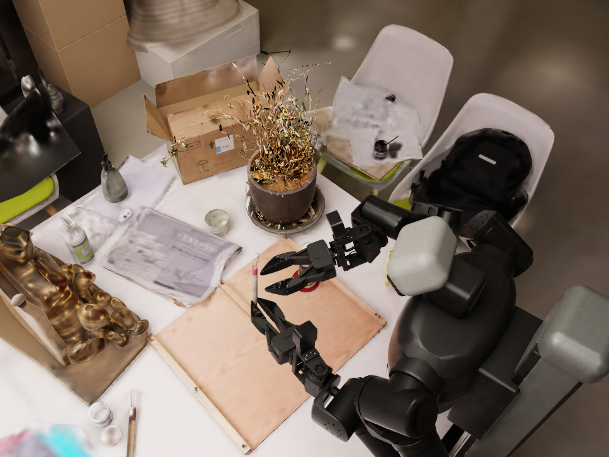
- lens-to-grey spray bottle located at (114, 190) distance: 2.08 m
- lens-to-white chair located at (423, 86) distance: 2.69 m
- lens-to-potted dried plant located at (288, 192) distance: 1.91 m
- lens-to-point (328, 216) distance: 1.35 m
- lens-to-point (489, 247) distance: 1.30 m
